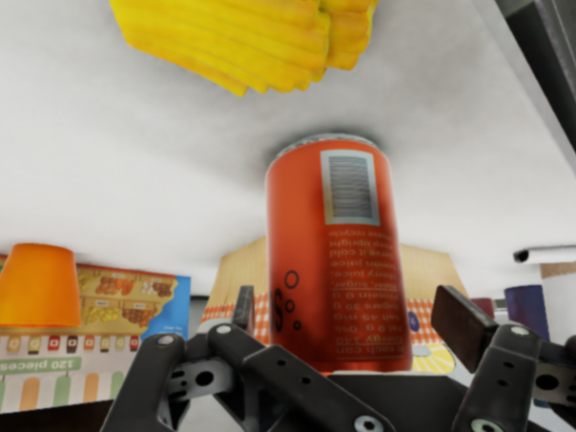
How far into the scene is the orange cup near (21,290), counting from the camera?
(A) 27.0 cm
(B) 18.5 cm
A
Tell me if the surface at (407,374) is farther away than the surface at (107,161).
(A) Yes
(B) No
B
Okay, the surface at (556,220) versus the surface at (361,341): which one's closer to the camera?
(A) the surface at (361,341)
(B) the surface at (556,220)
A
